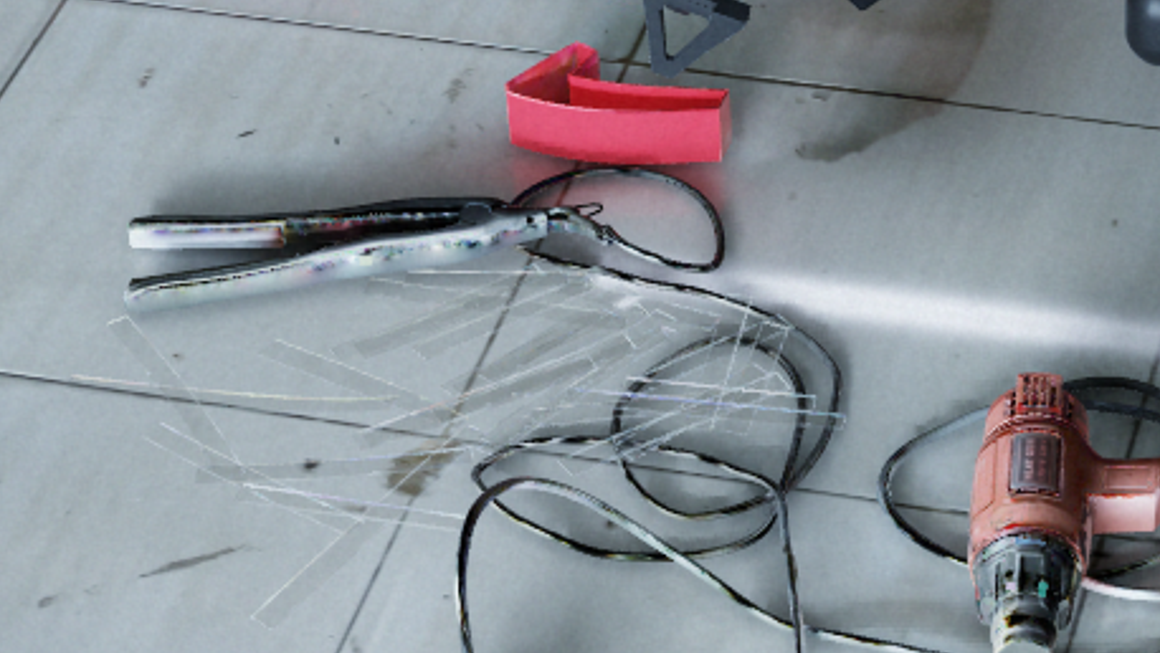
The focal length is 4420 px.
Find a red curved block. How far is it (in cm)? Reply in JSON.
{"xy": [578, 107], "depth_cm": 279.0}
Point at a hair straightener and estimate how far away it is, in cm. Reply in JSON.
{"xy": [457, 241], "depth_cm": 271.6}
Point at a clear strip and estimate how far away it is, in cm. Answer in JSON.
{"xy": [279, 350], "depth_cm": 267.5}
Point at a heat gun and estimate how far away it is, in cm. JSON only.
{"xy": [1065, 487], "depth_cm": 244.1}
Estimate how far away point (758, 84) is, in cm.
287.1
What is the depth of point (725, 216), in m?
2.761
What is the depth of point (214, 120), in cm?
287.4
